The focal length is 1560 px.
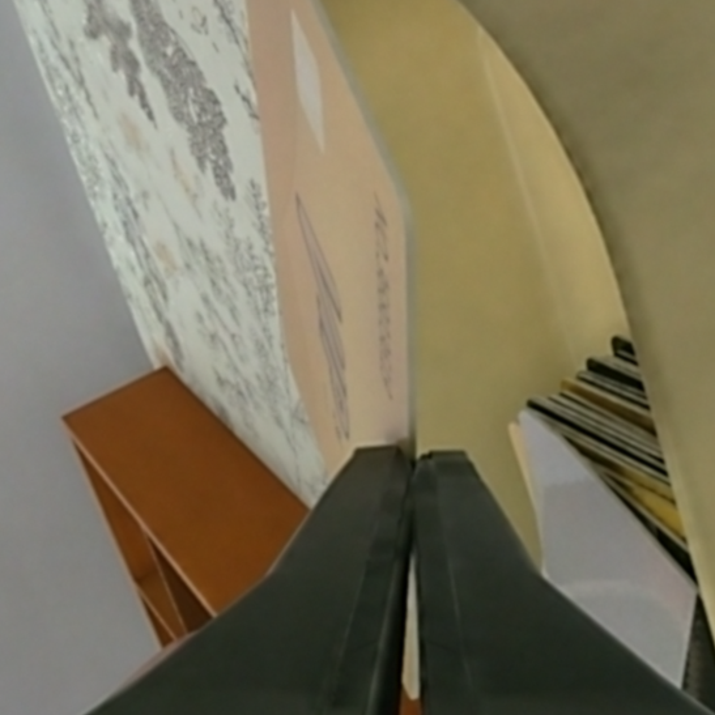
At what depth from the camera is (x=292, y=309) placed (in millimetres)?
194

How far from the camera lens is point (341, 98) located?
12.6 centimetres

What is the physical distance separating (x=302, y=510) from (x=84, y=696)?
29.9 cm

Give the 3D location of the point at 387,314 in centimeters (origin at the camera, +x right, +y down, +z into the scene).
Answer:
(0.3, -0.4, 13.2)

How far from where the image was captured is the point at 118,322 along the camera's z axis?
28.83 inches

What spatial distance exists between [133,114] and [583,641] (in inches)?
17.73

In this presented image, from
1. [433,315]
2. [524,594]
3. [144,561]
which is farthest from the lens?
[144,561]

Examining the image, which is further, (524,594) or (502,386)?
(502,386)

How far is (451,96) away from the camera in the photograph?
0.266 metres

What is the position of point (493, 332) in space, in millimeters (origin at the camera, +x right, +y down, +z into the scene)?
(25, -4, 281)

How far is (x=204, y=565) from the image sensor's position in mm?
546

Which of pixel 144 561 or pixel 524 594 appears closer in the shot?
pixel 524 594

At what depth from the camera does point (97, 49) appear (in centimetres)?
52.9

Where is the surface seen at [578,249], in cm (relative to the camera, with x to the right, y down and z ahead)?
(3.9, -1.9, 27.3)

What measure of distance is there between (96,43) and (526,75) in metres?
0.382

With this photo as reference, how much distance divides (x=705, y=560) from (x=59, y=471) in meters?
0.593

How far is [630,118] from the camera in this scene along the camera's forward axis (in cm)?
16.9

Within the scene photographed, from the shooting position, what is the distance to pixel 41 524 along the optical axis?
2.478ft

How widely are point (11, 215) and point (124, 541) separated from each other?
150mm

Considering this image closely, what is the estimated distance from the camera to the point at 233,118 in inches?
16.88

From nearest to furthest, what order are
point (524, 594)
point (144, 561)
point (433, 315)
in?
point (524, 594), point (433, 315), point (144, 561)
